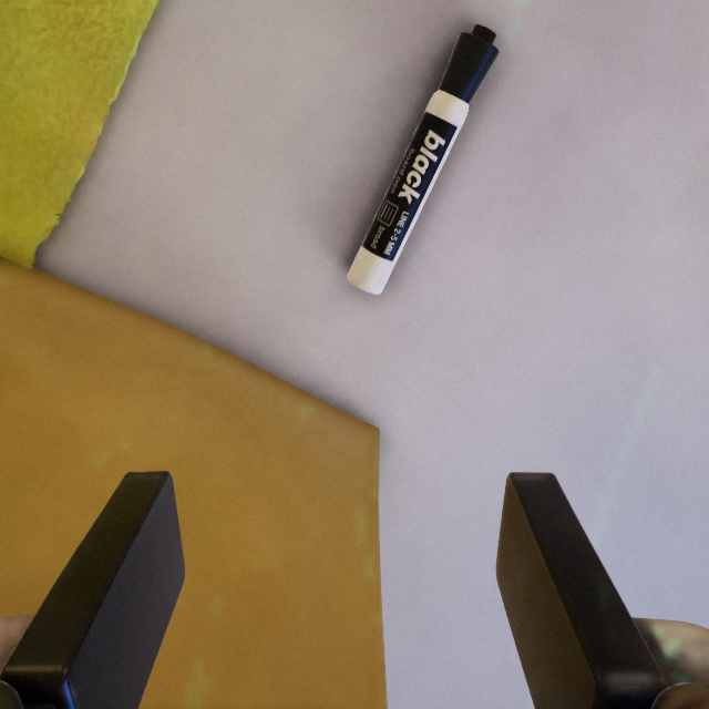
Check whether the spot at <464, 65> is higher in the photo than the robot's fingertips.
Yes.
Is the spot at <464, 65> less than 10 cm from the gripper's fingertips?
no
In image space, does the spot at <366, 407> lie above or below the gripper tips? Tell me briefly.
In the picture, the spot at <366, 407> is above the gripper tips.
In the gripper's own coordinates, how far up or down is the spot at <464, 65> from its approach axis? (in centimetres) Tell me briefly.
Go 7.5 cm up.
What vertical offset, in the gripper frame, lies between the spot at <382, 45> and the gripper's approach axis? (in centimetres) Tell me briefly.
Around 8.4 cm up, I think.
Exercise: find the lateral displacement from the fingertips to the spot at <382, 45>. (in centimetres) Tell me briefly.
Roughly 1.4 cm to the right.
